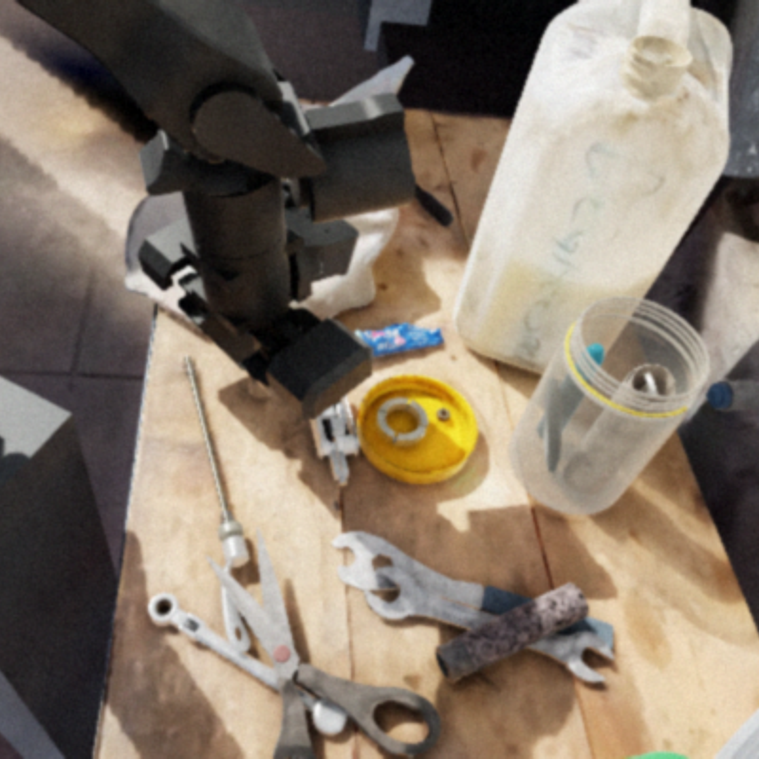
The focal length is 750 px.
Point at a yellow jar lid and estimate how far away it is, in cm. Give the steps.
Position in the image: (425, 462)
Opposite edges: (362, 402), (468, 455)
Apparent size = √((468 − 362)² + (455 − 402)²) = 119 px
True size ≈ 9.1 cm
Depth = focal length × true size ÷ apparent size = 750 × 9.1 ÷ 119 = 57.4 cm
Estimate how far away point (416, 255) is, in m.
0.711
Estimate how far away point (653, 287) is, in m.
0.846
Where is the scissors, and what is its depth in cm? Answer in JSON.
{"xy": [365, 703], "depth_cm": 43.9}
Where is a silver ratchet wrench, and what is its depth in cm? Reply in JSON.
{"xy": [188, 623], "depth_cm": 46.2}
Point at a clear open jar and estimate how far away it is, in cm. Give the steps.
Position in the image: (592, 431)
Opposite edges: (540, 502), (669, 309)
Apparent size = √((669 − 540)² + (502 − 309)²) = 232 px
True size ≈ 16.1 cm
Depth = focal length × true size ÷ apparent size = 750 × 16.1 ÷ 232 = 52.0 cm
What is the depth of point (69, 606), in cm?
70.2
